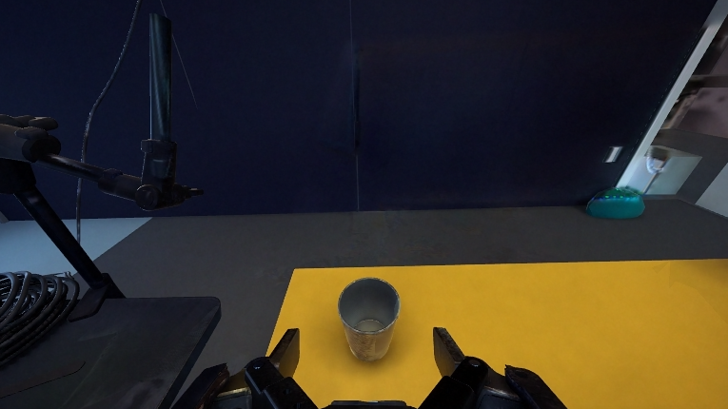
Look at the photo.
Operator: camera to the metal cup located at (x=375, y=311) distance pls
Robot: 289 millimeters.
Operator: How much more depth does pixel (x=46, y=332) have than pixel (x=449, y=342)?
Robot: 159 millimeters.
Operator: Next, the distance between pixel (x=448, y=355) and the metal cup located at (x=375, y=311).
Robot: 175 millimeters.
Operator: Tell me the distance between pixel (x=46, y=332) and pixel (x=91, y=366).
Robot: 97 millimeters.
